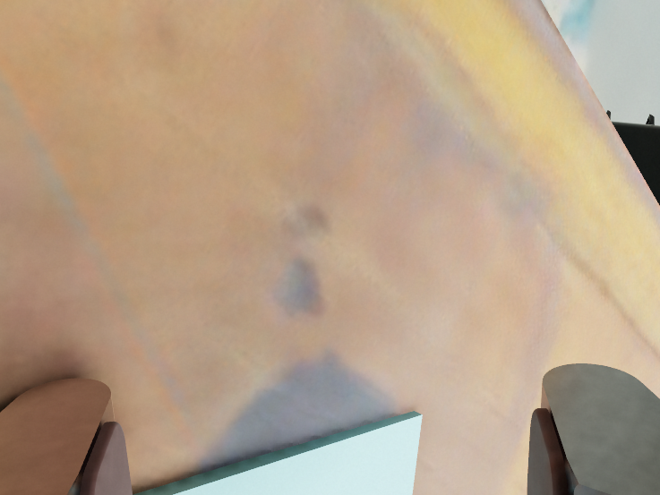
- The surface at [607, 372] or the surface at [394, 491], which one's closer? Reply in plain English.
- That would be the surface at [607, 372].
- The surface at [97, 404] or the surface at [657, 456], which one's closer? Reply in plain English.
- That would be the surface at [657, 456].
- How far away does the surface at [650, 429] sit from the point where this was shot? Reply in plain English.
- It's about 143 mm away.
